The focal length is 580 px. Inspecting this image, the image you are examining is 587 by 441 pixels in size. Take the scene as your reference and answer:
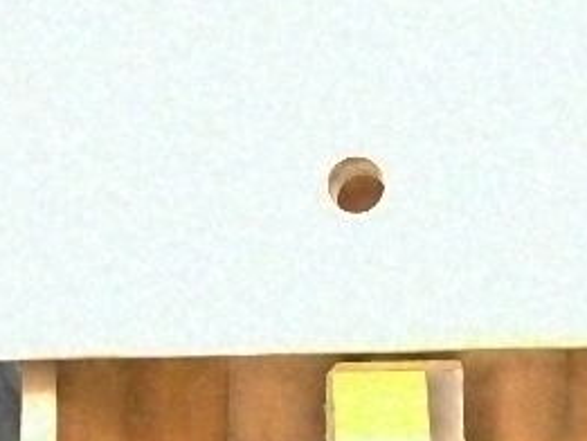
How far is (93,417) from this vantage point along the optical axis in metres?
0.10

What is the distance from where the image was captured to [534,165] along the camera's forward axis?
0.231 ft

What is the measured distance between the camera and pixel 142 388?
0.12 meters

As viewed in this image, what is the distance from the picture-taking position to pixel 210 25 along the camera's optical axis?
83mm

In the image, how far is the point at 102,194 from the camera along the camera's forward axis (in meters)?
0.08

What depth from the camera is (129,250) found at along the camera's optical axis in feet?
0.26

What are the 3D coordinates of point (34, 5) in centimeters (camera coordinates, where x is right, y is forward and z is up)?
(-3.1, 8.9, 2.7)

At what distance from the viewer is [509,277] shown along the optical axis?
0.225ft

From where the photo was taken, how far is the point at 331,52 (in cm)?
7.9

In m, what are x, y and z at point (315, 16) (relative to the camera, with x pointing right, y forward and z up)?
(0.005, 0.080, 0.026)

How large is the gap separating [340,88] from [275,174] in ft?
0.05

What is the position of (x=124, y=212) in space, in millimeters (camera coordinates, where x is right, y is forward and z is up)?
(-20, 81, 0)

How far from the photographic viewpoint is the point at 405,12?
0.255 feet
